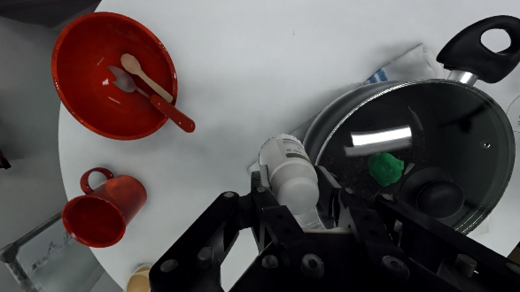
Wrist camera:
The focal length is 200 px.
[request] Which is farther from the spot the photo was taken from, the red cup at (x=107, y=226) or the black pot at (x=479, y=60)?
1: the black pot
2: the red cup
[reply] 2
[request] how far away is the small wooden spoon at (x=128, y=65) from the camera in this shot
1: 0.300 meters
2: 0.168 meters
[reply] 1
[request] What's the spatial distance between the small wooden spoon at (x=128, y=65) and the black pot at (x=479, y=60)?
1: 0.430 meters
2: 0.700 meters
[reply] 1
